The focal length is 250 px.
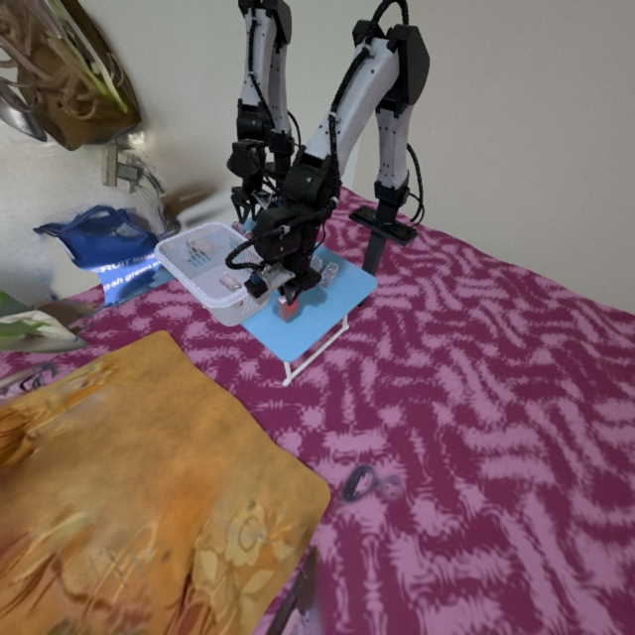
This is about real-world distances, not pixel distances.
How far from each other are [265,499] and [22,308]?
0.827m

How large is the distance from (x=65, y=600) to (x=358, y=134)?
1.004 meters

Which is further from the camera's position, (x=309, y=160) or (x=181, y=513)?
(x=181, y=513)

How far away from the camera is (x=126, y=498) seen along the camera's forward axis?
0.579 m

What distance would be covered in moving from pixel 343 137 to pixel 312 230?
0.465 feet

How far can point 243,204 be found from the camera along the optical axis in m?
0.717

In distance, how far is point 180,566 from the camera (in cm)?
51.7

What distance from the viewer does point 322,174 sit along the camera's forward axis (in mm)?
371

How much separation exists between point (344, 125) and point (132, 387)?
86.1cm

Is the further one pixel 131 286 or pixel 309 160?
pixel 131 286

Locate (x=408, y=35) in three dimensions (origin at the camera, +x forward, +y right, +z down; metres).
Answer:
(0.333, 0.122, -0.381)

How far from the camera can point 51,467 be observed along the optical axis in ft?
1.929

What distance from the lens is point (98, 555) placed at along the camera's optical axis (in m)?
0.518

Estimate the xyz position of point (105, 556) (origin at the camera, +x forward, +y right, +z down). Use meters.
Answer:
(0.518, -0.444, 0.500)

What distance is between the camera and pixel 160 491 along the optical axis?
1.936 ft

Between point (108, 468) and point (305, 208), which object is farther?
point (108, 468)

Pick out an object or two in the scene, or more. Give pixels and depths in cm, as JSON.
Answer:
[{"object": "green bag", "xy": [40, 334], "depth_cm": 66.4}, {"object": "white plastic basket", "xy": [212, 232], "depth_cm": 70.2}, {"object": "blue shopping bag", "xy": [130, 263], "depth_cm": 92.1}]

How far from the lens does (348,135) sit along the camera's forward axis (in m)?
0.378
